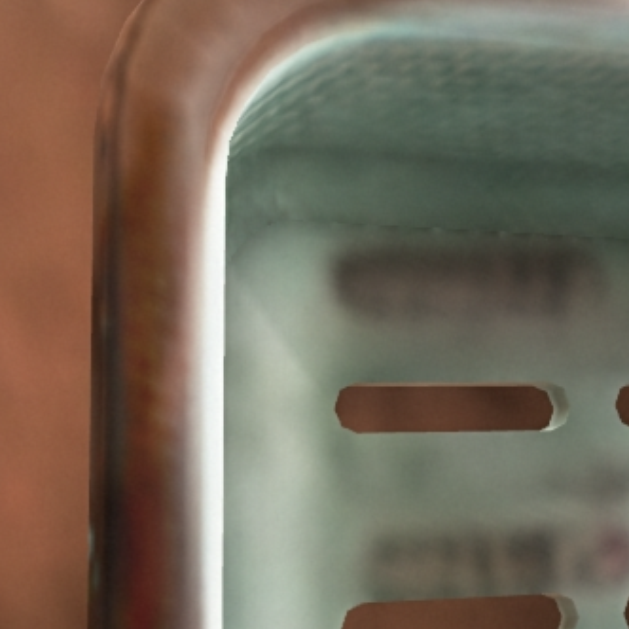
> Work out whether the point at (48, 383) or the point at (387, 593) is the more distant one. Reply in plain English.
the point at (48, 383)
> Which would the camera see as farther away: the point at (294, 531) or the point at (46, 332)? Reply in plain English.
The point at (46, 332) is further away.
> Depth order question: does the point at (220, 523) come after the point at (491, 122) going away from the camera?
no
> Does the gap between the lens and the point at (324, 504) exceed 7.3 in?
no
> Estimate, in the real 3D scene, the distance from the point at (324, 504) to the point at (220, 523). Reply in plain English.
Around 1 in, point to point.
